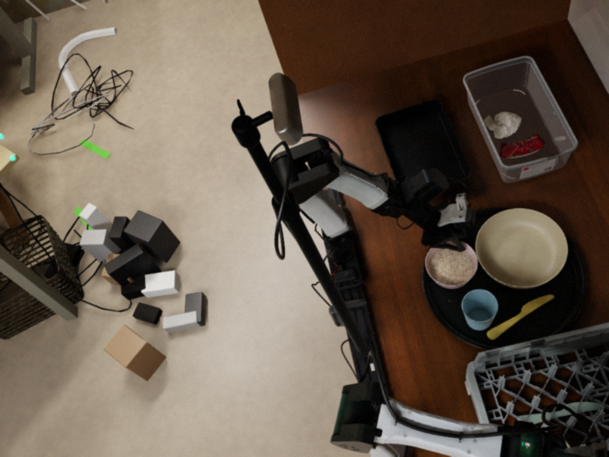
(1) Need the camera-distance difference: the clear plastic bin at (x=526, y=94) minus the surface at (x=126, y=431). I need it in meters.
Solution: -0.57
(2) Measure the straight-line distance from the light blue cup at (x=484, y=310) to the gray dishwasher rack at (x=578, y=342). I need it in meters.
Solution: 0.21
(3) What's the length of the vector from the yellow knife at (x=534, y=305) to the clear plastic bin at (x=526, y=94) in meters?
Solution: 0.61
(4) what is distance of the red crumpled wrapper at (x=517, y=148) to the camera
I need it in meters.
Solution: 1.66
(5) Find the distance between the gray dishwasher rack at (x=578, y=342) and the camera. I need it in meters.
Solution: 1.37
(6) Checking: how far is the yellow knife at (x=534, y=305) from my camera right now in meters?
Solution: 1.47
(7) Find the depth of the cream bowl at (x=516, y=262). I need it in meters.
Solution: 1.53
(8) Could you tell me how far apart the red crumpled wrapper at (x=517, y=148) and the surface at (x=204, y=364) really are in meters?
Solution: 1.35
